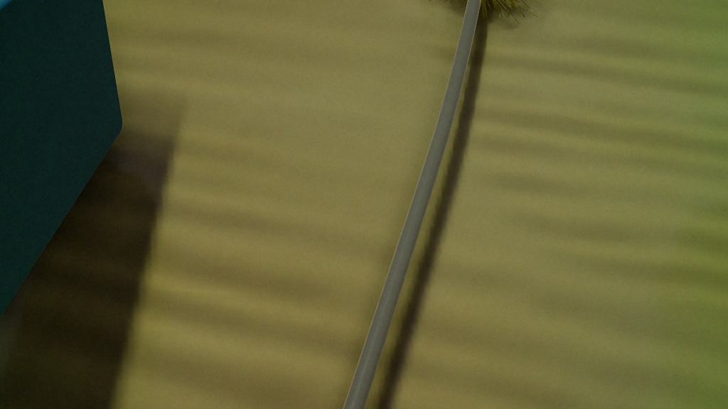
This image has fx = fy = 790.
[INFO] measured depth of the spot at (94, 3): 3.1 inches
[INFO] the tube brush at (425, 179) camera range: 3.1 inches
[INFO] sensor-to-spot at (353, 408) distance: 2.4 inches
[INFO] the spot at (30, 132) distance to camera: 2.6 inches
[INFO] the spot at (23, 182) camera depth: 2.5 inches
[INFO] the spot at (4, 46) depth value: 2.4 inches
